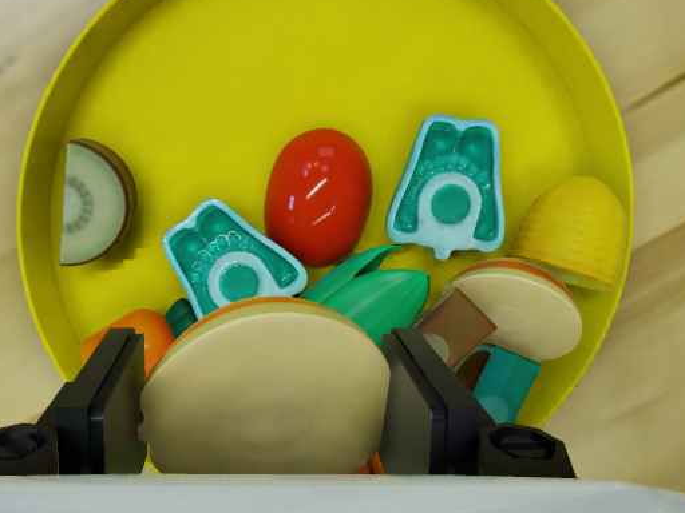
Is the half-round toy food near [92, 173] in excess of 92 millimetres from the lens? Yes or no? yes
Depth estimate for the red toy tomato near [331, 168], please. roughly 237 millimetres
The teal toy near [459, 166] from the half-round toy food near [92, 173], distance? roughly 146 millimetres
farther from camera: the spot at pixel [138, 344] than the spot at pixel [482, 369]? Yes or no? no
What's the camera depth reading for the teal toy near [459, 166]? roughly 251 millimetres
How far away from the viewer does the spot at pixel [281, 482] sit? roughly 62 millimetres
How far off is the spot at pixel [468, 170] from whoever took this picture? roughly 252 millimetres
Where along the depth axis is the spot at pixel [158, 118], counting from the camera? roughly 240 millimetres
